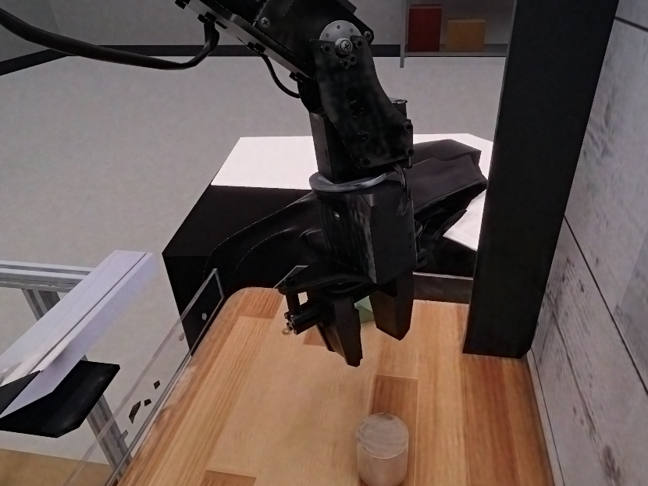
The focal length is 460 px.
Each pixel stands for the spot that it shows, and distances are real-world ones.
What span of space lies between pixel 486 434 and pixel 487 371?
0.171ft

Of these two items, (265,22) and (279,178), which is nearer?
(265,22)

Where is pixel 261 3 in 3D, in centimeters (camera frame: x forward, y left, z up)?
(19.9, 2.7, 10.2)

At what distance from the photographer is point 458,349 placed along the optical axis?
1.133 ft

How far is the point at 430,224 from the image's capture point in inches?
21.87

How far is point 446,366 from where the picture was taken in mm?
332

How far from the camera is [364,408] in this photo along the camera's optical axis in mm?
307

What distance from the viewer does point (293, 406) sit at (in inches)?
12.28

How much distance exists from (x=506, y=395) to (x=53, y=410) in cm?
32.1

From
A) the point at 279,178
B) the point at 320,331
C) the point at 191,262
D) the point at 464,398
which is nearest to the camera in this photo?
the point at 320,331

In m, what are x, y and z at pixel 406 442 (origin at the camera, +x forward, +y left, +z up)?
(0.250, -0.045, -0.108)

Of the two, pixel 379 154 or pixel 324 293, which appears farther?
pixel 324 293

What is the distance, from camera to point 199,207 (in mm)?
681

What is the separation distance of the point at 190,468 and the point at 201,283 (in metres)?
0.333

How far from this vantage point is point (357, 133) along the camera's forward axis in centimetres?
21.3

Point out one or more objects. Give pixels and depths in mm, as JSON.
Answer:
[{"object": "cylinder", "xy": [390, 433], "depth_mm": 255}]

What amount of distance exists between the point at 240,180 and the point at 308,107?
0.516 metres

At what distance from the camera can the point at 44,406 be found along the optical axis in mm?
352
